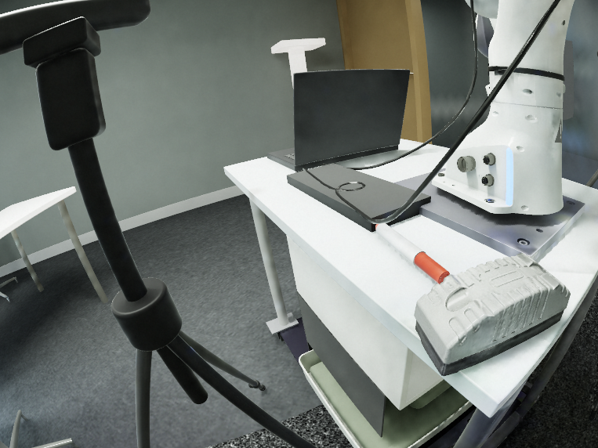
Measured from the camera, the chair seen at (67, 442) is 662 mm away.
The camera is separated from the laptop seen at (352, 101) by 669 mm.
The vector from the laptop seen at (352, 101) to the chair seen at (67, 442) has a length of 1482 mm.
